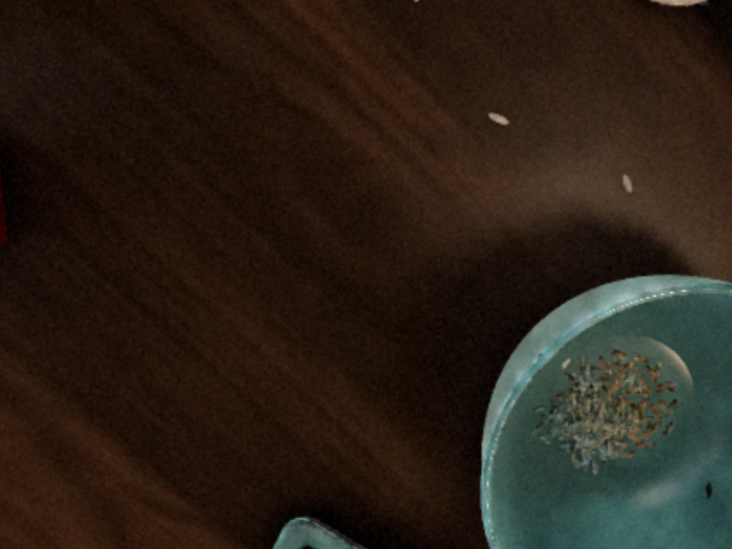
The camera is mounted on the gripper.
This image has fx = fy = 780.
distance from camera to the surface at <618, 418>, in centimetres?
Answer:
21.7
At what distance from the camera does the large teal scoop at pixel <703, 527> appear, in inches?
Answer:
8.3
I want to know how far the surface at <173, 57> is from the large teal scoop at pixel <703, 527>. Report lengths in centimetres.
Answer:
19.2
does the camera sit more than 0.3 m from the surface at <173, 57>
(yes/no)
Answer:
No.
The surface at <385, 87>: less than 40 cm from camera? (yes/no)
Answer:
Yes.
